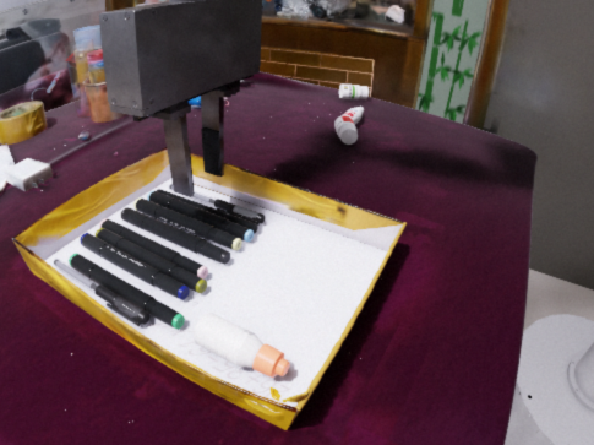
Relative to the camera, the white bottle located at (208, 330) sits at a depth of 28 cm.
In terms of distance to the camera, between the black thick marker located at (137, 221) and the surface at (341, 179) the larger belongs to the surface at (341, 179).
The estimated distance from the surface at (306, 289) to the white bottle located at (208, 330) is 11 cm.
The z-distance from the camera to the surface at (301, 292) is 36 cm.
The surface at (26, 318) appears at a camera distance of 31 cm.
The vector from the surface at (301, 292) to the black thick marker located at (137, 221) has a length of 20 cm.
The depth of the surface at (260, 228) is 44 cm.
